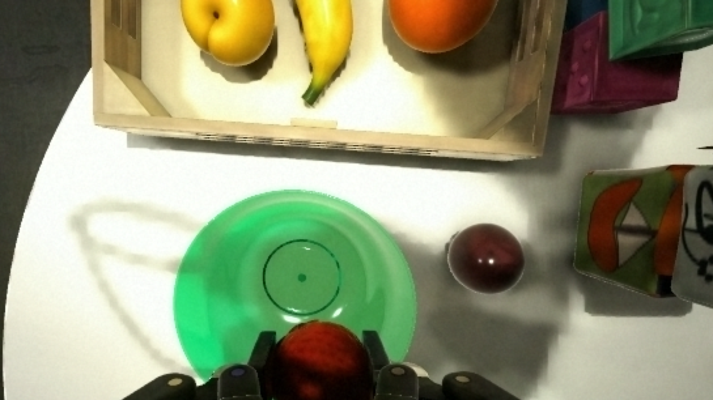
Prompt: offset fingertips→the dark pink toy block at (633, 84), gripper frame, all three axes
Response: 201 millimetres to the right, 138 millimetres up and 87 millimetres forward in the hand's frame.

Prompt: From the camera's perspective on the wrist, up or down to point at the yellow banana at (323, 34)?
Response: The answer is up.

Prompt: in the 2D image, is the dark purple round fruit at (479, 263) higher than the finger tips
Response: Yes.

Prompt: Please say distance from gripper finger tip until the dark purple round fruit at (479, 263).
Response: Approximately 150 millimetres.

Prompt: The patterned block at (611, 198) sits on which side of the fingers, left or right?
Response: Right, no doubt.

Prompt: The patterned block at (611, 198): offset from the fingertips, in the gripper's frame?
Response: The TCP reaches the patterned block at (611, 198) after a tool-frame translation of 206 millimetres to the right, 66 millimetres up and 103 millimetres forward.

